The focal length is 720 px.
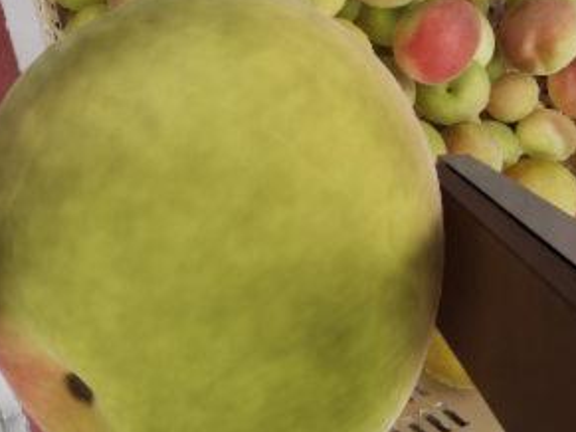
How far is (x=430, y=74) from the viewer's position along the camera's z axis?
1.591ft

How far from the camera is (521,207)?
6.8 centimetres

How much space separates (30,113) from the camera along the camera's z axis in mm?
62

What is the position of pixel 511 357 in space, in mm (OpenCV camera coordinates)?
(17, 11, 60)

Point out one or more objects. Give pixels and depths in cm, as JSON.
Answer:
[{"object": "green peach", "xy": [262, 215], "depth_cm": 5.7}]

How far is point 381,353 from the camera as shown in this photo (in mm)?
65

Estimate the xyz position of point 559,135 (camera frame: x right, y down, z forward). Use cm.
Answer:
(20.2, -6.2, 57.2)

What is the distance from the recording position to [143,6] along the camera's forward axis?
64 mm

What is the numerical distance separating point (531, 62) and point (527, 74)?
0.064ft

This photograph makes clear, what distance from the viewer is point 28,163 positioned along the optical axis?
60mm

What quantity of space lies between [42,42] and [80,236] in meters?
0.33

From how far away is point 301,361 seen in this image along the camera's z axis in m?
0.06

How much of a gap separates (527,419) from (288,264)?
21 millimetres

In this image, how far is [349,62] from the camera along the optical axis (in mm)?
64
